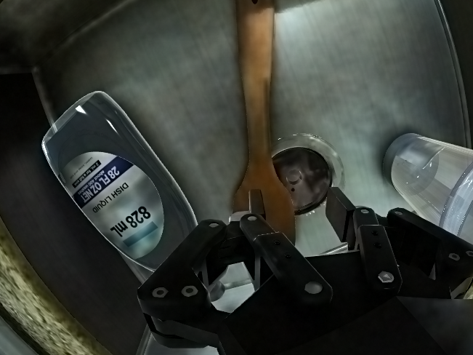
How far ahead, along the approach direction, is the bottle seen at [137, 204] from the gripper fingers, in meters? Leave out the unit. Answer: 0.064
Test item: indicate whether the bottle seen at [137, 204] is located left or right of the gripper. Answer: left
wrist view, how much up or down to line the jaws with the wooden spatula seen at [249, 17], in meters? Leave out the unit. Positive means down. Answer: -0.146
